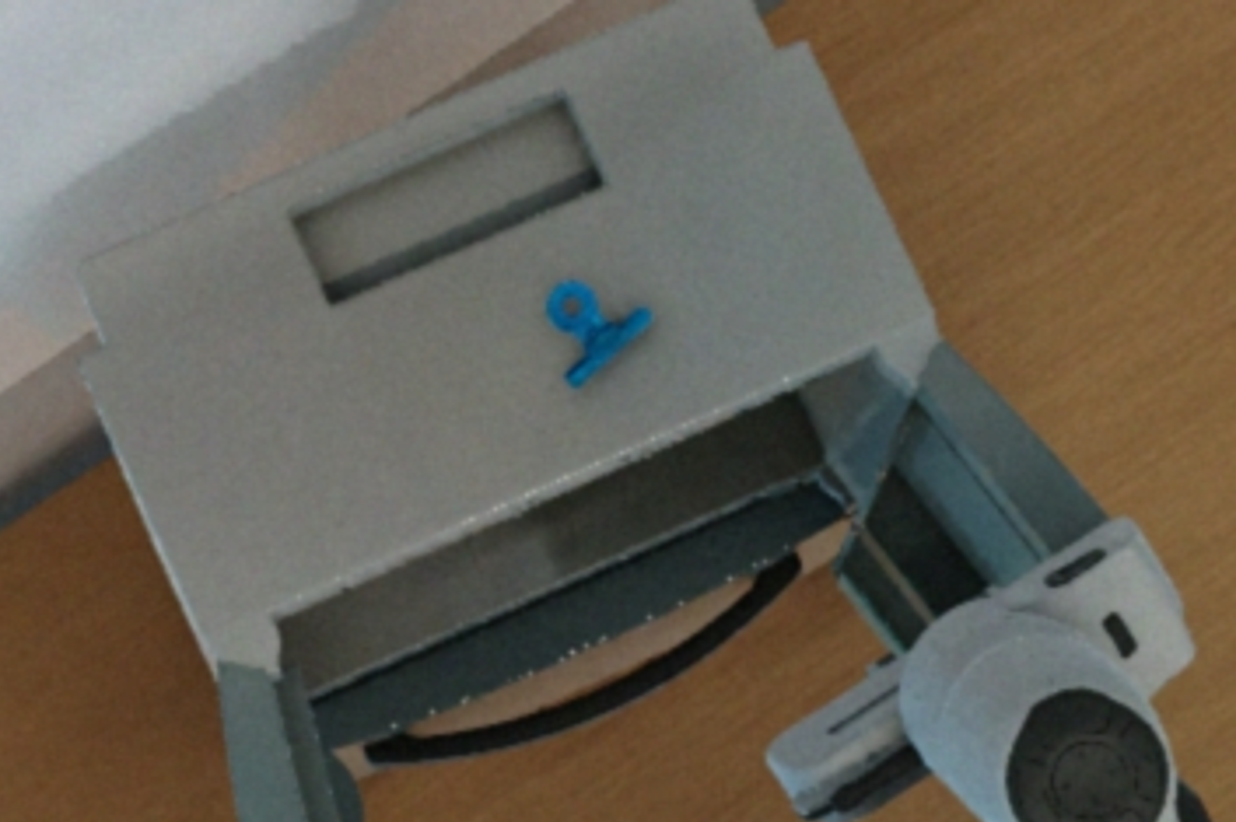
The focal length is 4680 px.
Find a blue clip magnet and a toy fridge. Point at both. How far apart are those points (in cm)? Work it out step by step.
Blue clip magnet: pixel (600, 334), depth ~ 220.9 cm
Toy fridge: pixel (362, 592), depth ~ 255.6 cm
Offset in the image plane ~ 18.2 cm
Depth offset = 255.6 - 220.9 = 34.7 cm
Straight-line distance = sqrt(offset in the image plane**2 + depth offset**2) = sqrt(18.2**2 + 34.7**2) = 39.2 cm
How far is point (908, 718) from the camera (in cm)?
207.2
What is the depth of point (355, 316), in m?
2.21
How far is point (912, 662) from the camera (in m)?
2.08
